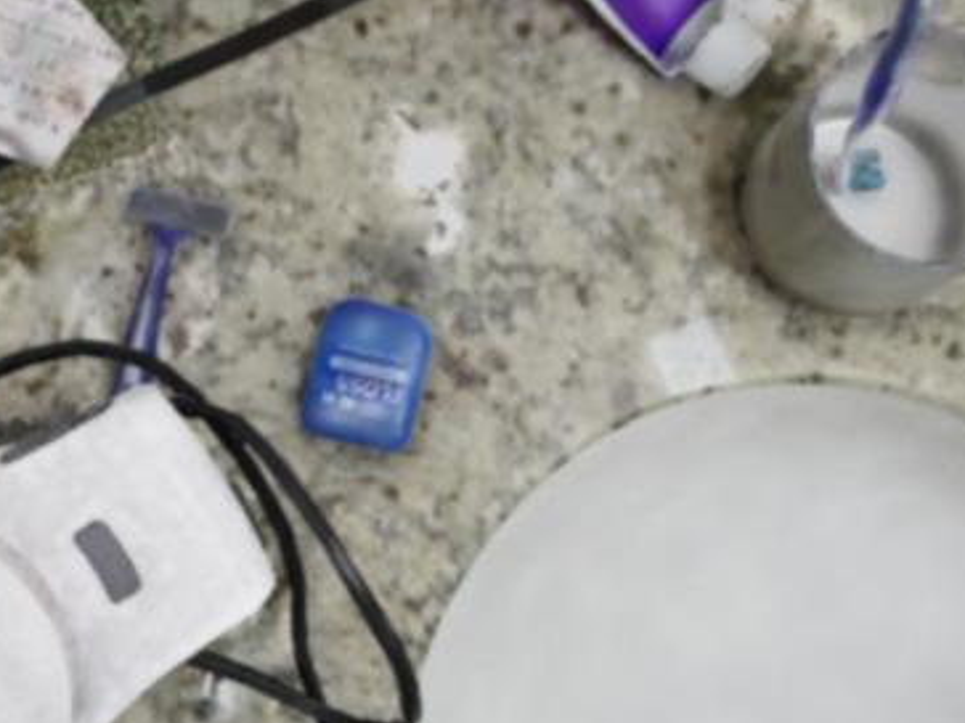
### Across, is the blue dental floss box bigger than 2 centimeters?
yes

